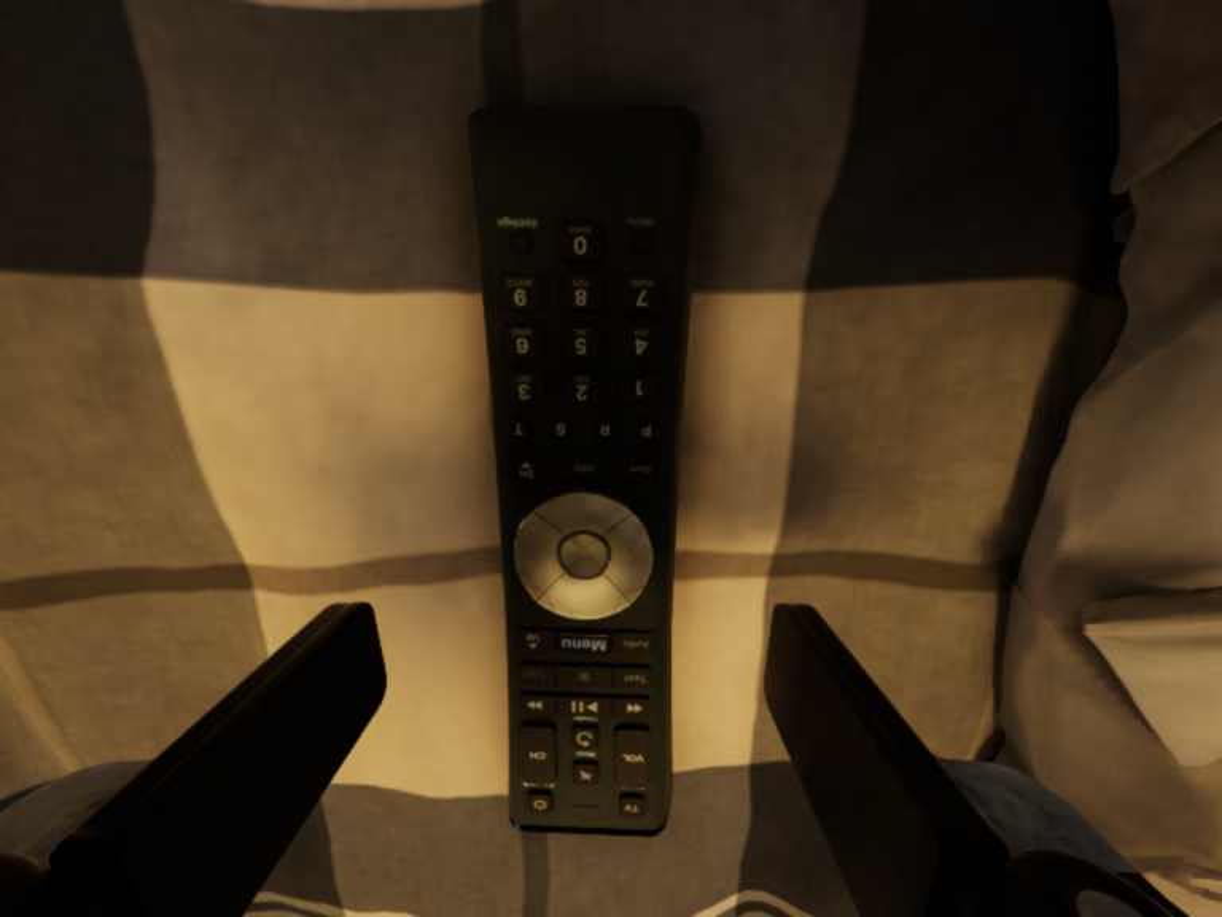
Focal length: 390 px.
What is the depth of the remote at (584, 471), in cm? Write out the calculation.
Physical span ≈ 18.2 cm
Opposite edges: (584, 105), (584, 833)
Apparent span = 833 - 105 = 728 px
Depth = focal length * physical span / apparent span = 390 * 18.2 / 728 = 9.8 cm
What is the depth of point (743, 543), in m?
0.116
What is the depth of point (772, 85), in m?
0.084
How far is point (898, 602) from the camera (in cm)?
11.8
